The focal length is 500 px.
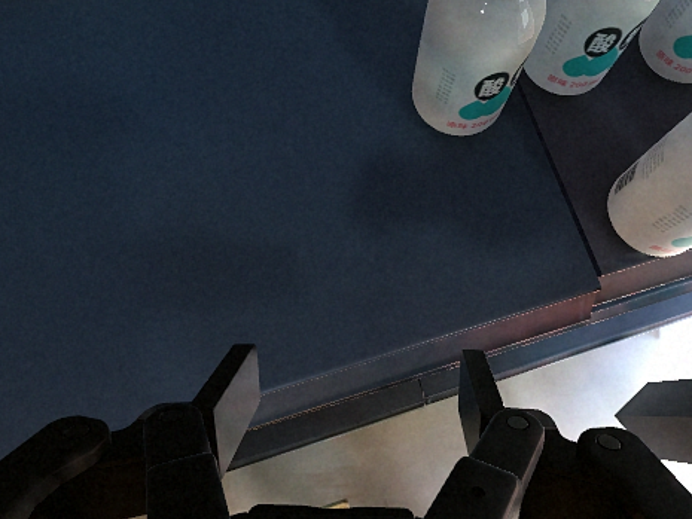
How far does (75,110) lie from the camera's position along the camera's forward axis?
1.050 feet

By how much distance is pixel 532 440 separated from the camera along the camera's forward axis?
0.10 meters

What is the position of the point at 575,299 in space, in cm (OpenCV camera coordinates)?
(13.9, 2.4, 28.9)

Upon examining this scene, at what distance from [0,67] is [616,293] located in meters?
0.41

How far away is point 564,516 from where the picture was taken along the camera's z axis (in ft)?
0.34

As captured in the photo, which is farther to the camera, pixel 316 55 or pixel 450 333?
pixel 316 55

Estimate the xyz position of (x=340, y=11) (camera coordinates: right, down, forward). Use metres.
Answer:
(-0.003, -0.168, 0.343)

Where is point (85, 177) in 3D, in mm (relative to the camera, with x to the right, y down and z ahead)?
(-150, -47, 307)

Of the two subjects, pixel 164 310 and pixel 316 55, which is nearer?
pixel 164 310

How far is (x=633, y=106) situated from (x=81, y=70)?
1.173 ft

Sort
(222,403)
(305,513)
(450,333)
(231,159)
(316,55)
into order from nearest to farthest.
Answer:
(305,513) → (222,403) → (450,333) → (231,159) → (316,55)

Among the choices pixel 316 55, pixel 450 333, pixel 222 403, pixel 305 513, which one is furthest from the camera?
pixel 316 55

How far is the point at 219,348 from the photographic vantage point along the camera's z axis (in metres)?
0.28

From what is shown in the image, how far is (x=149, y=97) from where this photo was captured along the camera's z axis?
323 mm

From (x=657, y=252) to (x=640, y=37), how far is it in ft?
0.52

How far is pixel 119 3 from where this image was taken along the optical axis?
34.4 centimetres

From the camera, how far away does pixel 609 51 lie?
275 millimetres

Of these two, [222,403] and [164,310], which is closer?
[222,403]

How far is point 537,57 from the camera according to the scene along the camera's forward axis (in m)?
0.30

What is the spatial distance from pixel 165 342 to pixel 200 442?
0.18 metres

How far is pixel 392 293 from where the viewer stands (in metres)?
0.28

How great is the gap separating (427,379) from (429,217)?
0.82 metres

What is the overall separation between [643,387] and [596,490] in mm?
1328
